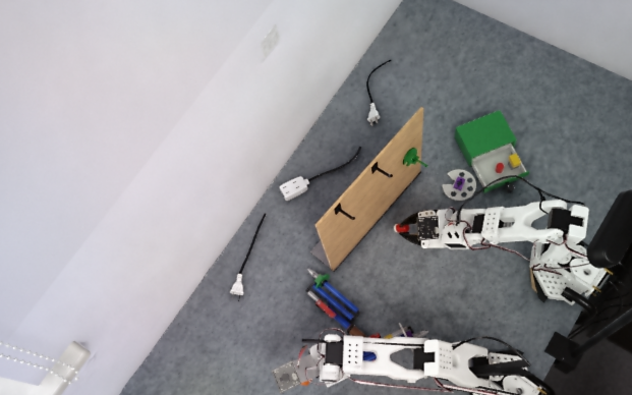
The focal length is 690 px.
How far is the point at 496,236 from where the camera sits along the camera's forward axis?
1091mm

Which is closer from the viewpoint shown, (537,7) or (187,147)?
(187,147)

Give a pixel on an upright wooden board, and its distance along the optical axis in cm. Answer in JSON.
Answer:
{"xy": [335, 225], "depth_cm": 112.8}

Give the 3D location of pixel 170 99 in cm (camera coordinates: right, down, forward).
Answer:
(-19.4, -13.1, 92.5)

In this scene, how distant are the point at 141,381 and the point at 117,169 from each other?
52.5cm

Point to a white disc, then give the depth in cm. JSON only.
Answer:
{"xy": [455, 173], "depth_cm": 133.8}

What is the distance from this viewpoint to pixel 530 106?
137.5 centimetres

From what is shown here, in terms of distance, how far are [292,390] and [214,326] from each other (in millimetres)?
190

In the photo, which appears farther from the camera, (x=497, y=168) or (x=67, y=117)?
(x=497, y=168)

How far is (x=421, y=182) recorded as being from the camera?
1343 mm

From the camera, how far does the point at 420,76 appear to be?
143.0 cm

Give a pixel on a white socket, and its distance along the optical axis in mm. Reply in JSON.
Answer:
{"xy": [288, 193], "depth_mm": 1346}

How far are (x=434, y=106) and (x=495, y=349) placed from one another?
495 mm

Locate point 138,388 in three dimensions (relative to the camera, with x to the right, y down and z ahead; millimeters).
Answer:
(-323, 348, 1262)

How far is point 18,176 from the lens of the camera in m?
0.749

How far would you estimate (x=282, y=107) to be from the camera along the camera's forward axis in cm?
124.6

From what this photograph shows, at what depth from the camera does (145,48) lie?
2.707ft

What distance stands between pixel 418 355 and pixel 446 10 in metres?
0.794

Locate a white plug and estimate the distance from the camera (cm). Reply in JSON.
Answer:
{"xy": [238, 285], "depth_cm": 129.9}

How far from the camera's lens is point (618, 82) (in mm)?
1372
